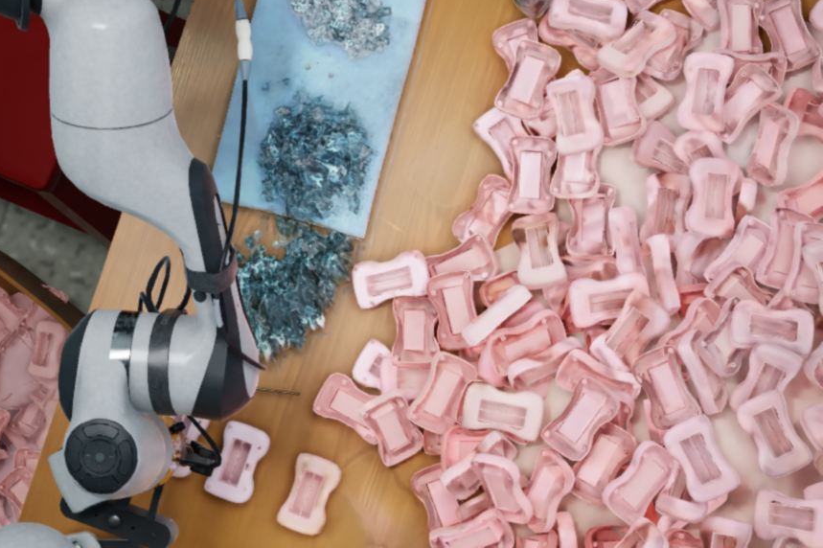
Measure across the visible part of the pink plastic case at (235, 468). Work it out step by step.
Real size ≈ 8.5 cm
Edge pixels: (224, 499), (251, 426)
Size in the image = √((251 - 224)² + (499 - 426)²) = 78 px
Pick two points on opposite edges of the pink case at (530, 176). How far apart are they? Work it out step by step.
Real size ≈ 8.5 cm
Edge pixels: (529, 213), (533, 136)
Size in the image = √((533 - 529)² + (213 - 136)²) = 77 px
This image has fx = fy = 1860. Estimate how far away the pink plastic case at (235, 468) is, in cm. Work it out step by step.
Depth = focal length × real size / size in the image = 1860 × 8.5 / 78 = 202.7 cm
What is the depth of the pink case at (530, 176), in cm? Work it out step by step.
Depth = focal length × real size / size in the image = 1860 × 8.5 / 77 = 205.3 cm
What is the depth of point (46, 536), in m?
1.731
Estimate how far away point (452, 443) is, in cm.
201.5
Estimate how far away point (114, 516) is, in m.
1.883
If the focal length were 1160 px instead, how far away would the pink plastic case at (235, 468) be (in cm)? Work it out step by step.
Depth = focal length × real size / size in the image = 1160 × 8.5 / 78 = 126.4 cm
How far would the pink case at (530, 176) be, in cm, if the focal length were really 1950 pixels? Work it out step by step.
Depth = focal length × real size / size in the image = 1950 × 8.5 / 77 = 215.3 cm
